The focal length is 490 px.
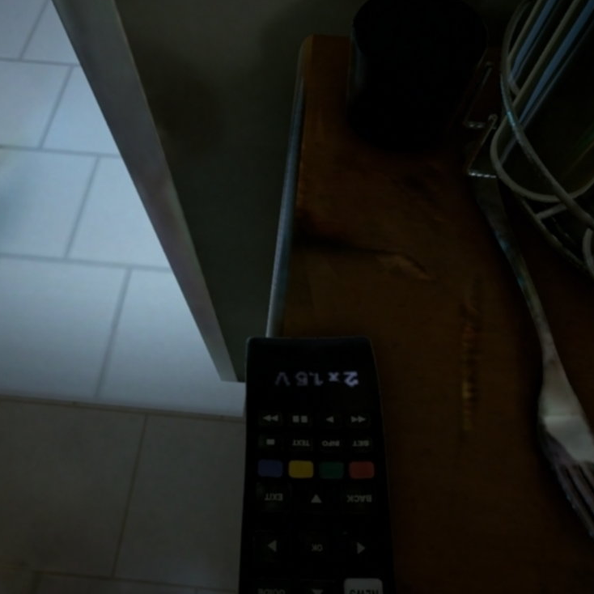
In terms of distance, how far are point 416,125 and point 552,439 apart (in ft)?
0.45

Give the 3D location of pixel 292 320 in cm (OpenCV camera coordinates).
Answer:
(-0.2, 0.9, 19.4)

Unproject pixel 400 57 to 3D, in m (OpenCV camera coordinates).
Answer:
(0.041, -0.096, 0.195)

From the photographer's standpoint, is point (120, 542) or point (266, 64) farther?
point (120, 542)

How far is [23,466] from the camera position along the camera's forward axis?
99.2 centimetres

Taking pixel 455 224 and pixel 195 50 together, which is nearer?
pixel 455 224

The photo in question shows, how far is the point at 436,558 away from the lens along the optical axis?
15.8cm

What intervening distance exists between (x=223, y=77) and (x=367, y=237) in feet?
0.63

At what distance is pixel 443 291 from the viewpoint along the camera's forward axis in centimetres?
20.1

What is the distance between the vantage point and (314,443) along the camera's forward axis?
0.15 meters

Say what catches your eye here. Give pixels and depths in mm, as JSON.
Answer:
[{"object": "fork", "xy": [565, 438], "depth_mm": 173}, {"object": "wire spice rack", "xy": [564, 225], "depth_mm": 208}, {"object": "black remote control", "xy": [344, 523], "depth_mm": 138}, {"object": "black cylinder", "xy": [408, 92], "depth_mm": 199}]

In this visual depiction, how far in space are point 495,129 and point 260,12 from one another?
0.16m

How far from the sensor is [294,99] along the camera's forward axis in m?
0.26

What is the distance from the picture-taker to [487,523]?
0.535 ft

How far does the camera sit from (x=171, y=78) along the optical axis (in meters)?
0.34

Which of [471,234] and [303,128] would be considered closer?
[471,234]

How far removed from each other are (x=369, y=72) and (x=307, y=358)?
12.2 cm

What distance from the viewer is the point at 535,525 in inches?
6.42
